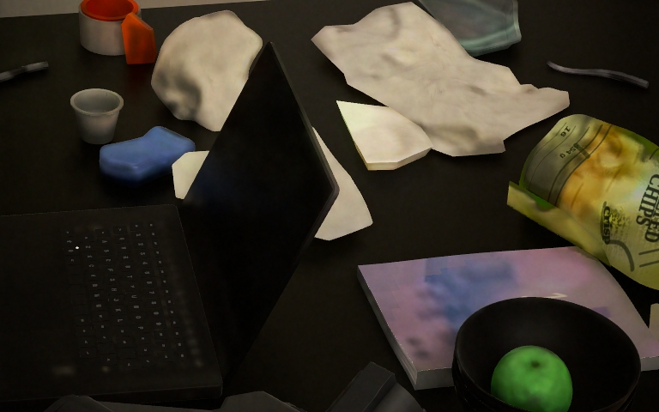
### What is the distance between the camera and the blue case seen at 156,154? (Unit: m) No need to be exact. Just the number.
2.0

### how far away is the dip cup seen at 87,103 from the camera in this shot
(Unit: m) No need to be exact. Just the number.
2.1

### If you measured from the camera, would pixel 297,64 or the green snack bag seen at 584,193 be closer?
green snack bag seen at 584,193

